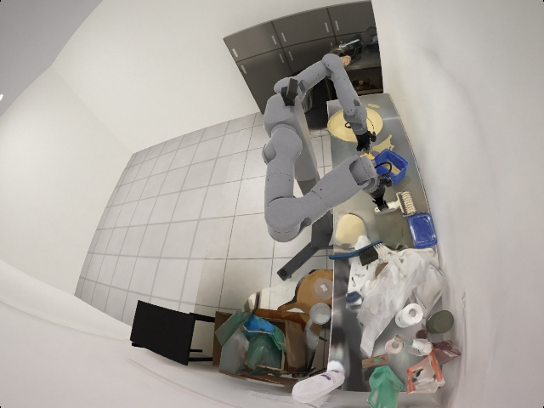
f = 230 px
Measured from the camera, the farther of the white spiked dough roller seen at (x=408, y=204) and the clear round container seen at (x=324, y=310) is the clear round container.
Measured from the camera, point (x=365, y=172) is 28 inches away.
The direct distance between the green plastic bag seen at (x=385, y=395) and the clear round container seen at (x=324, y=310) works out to 28 inches.
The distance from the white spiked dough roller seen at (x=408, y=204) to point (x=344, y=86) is 24 inches.
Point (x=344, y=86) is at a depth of 37 inches.
